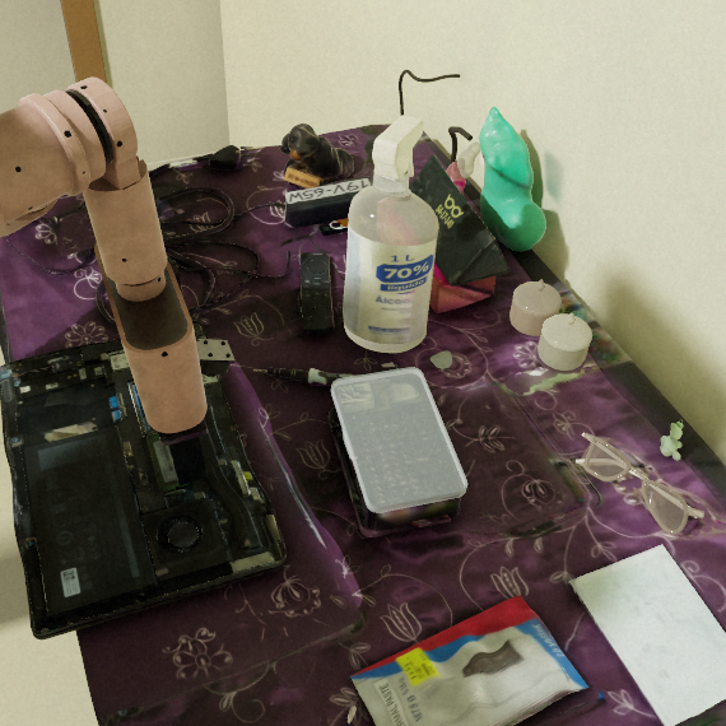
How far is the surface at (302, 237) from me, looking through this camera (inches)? 44.8
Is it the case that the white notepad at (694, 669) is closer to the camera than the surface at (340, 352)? Yes.
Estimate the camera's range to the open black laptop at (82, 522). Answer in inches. 31.7
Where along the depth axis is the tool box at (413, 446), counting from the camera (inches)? 33.1
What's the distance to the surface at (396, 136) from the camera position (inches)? 32.8
